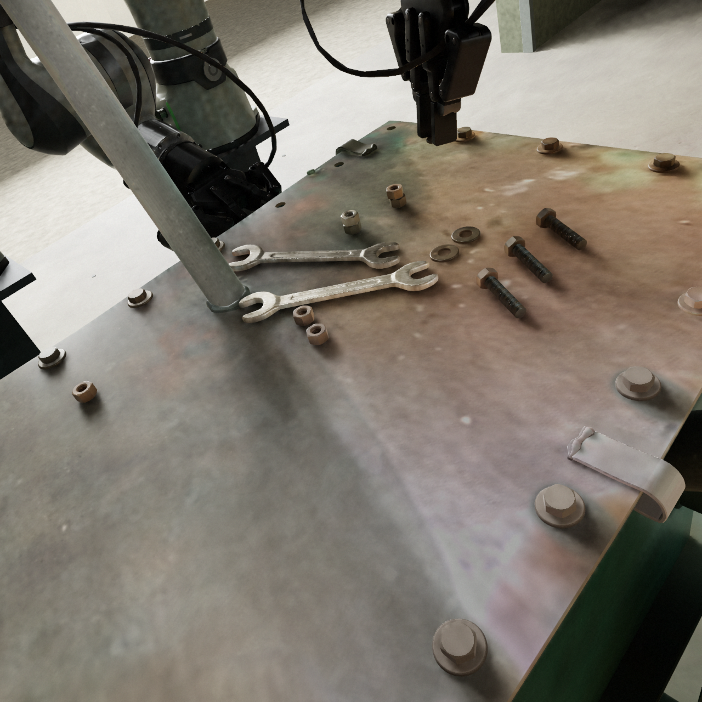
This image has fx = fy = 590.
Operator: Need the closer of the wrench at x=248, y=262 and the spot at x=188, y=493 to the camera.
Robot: the spot at x=188, y=493
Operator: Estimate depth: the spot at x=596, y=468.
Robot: about 305mm
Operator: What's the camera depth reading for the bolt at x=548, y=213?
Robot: about 464mm
